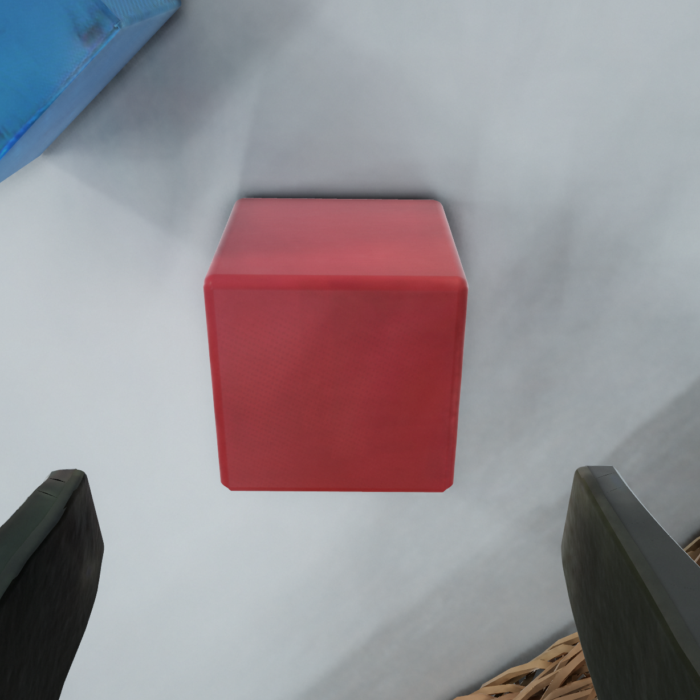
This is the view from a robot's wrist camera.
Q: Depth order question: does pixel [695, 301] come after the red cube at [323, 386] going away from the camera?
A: yes
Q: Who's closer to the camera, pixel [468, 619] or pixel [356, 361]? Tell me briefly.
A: Weighing pixel [468, 619] against pixel [356, 361] for camera distance, the nearer is pixel [356, 361].
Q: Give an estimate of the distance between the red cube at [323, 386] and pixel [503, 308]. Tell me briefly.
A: The straight-line distance between the red cube at [323, 386] and pixel [503, 308] is 67 mm.
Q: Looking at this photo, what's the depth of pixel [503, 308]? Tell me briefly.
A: From where the picture was taken, pixel [503, 308] is about 202 mm away.
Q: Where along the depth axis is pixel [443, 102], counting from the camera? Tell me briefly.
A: Pixel [443, 102] is at a depth of 178 mm.
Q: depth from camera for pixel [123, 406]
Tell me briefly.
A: The depth of pixel [123, 406] is 216 mm.
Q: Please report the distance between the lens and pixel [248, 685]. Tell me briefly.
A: The range from the camera to pixel [248, 685] is 267 mm.
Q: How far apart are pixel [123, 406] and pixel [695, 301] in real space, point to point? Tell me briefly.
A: The straight-line distance between pixel [123, 406] and pixel [695, 301] is 153 mm.
